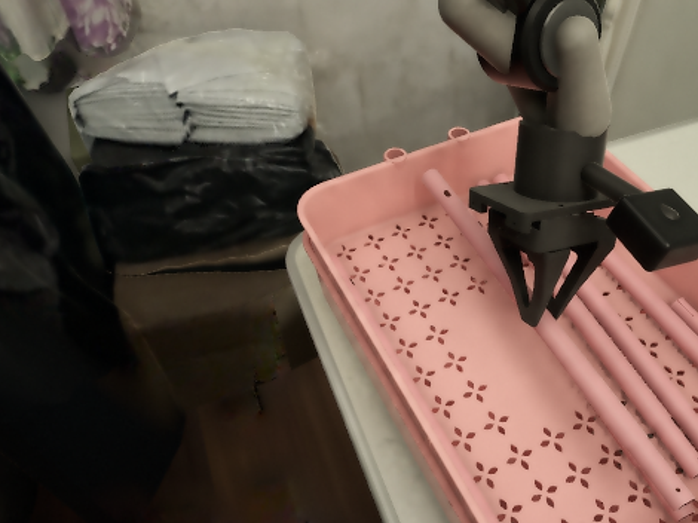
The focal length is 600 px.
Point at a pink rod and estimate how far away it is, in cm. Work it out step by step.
Location: (581, 378)
Opposite edges: (540, 320), (686, 506)
Apparent span = sqrt((686 - 540)^2 + (506 - 320)^2) = 236 px
Actual span: about 14.8 cm
Depth = focal length * actual span / apparent span = 600 * 14.8 / 236 = 37.6 cm
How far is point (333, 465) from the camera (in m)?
1.20
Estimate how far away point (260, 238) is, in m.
1.09
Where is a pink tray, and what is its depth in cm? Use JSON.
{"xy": [447, 505], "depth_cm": 43.5}
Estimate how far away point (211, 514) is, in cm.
113.9
